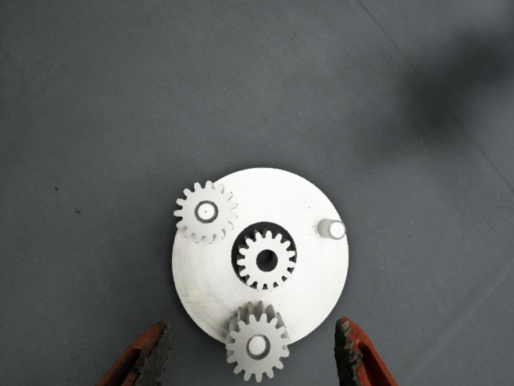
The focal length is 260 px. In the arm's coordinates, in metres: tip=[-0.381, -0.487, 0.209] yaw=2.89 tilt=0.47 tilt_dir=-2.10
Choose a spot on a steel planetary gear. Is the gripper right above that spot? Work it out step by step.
Steel planetary gear: pixel (276, 246)
Spot straight below the gripper: (243, 270)
Error right in the picture ~ 0.021 m
Error up in the picture ~ 0.021 m
Picture right, in the arm's axes = (cos(yaw), sin(yaw)) = (cos(2.89), sin(2.89)) = (-0.969, 0.249)
Picture up, in the arm's axes = (-sin(yaw), cos(yaw)) = (-0.249, -0.969)
Move = error right * picture right + error up * picture up = 0.021 * (-0.969, 0.249) + 0.021 * (-0.249, -0.969) = (-0.026, -0.015) m
Goal = tip + move = (-0.381, -0.487) + (-0.026, -0.015) = (-0.407, -0.502) m
Length of the move = sqrt((-0.026)**2 + (-0.015)**2) = 0.030 m
Lined up (within 0.02 m)? 0.030 >= 0.02, so no
